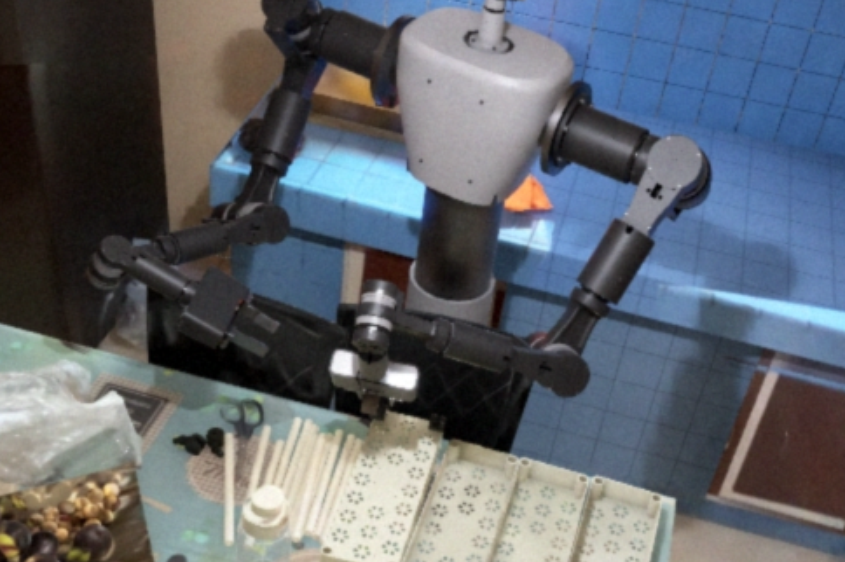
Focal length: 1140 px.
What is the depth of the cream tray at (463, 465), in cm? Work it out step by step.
Real size ≈ 13.5 cm
Edges: (418, 520), (491, 543)
Size in pixels = √((491 − 418)² + (543 − 520)²) = 77 px
Distance = focal length × real size ÷ size in pixels = 1140 × 13.5 ÷ 77 = 199.9 cm
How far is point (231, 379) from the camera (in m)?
2.226
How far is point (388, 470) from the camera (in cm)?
201.3
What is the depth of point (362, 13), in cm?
303.8
